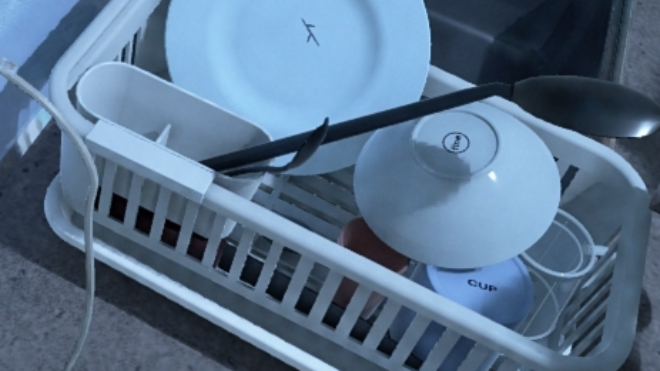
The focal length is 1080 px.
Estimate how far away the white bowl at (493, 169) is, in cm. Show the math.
Real size ≈ 14.5 cm
Opposite edges: (363, 217), (555, 163)
Size in the image = √((555 - 363)² + (217 - 163)²) = 199 px
Distance from the camera = focal length × real size / size in the image = 1080 × 14.5 / 199 = 78.7 cm
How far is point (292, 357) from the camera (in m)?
0.780
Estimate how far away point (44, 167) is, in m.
0.922
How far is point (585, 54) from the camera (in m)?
1.292
